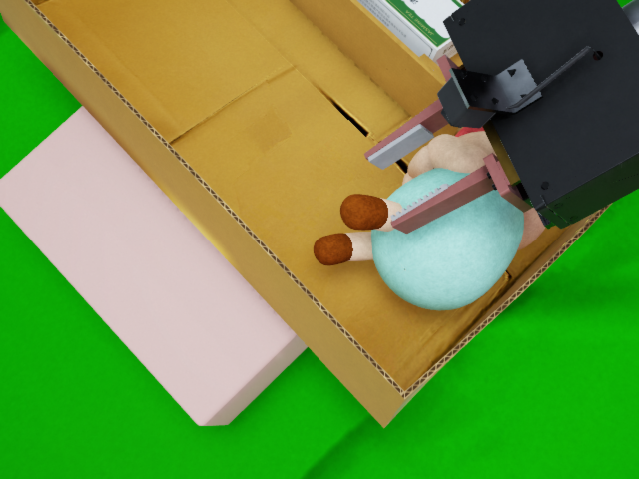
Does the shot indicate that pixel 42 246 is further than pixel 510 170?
Yes

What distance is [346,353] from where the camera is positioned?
0.530 meters

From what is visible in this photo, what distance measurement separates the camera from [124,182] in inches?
25.06

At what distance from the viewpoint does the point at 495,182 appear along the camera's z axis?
44.4cm

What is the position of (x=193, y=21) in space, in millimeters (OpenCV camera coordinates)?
(-109, -188, 689)

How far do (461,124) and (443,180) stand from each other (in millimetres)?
108

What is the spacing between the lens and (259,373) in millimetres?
604

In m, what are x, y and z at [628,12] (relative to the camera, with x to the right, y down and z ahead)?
(0.164, -0.121, 0.425)

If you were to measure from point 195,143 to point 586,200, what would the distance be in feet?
1.059

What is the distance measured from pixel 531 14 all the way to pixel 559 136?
0.254 feet

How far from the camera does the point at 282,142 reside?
25.71 inches

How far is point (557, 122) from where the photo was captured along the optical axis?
1.406ft

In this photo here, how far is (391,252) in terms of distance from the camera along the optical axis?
1.763 feet

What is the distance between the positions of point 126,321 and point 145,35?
0.242 metres

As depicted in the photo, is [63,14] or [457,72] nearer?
[457,72]

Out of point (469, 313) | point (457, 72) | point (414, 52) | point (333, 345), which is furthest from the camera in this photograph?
point (414, 52)

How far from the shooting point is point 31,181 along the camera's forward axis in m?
0.642

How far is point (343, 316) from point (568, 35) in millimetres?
261

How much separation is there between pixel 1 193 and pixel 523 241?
41.1cm

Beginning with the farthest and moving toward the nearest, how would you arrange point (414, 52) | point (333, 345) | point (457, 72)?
point (414, 52) > point (333, 345) > point (457, 72)

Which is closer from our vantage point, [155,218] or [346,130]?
[155,218]

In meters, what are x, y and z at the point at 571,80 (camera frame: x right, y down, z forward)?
(0.135, -0.085, 0.430)

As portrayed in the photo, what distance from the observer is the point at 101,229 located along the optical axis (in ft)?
2.064
